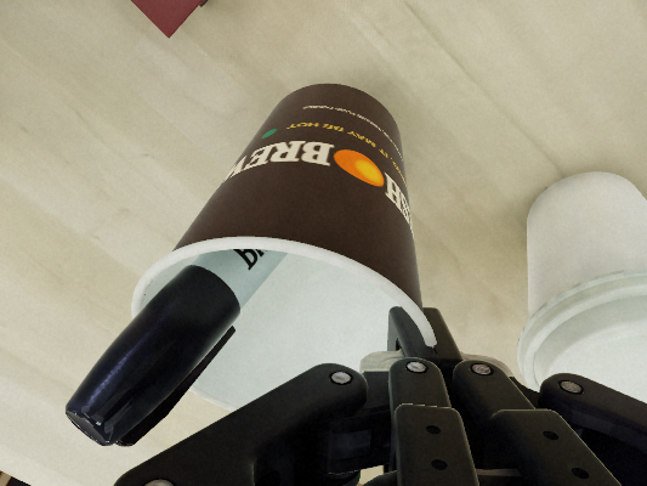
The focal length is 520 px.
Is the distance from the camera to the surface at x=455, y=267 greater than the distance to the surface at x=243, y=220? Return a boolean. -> True
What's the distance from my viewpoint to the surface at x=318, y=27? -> Approx. 9 in
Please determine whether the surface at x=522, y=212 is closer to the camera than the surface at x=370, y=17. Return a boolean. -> False
